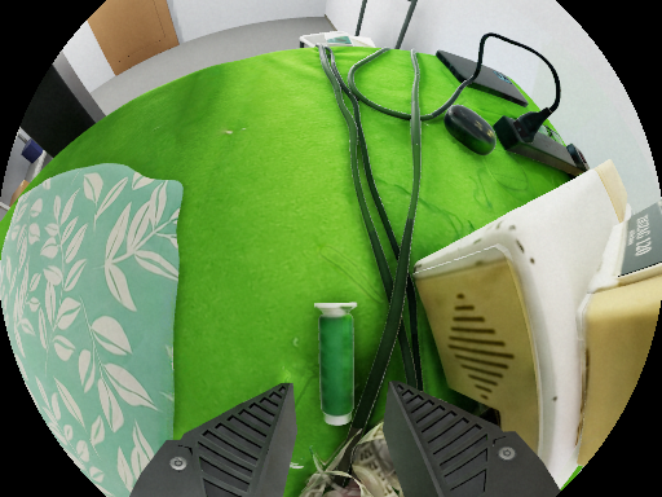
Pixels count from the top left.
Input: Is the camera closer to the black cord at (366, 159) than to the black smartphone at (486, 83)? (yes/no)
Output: yes
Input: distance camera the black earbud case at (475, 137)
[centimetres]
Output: 15.5
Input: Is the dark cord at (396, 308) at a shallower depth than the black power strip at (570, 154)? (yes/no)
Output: yes
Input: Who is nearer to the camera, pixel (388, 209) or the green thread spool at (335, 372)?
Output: green thread spool at (335, 372)
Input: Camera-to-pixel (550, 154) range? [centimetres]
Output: 17.6
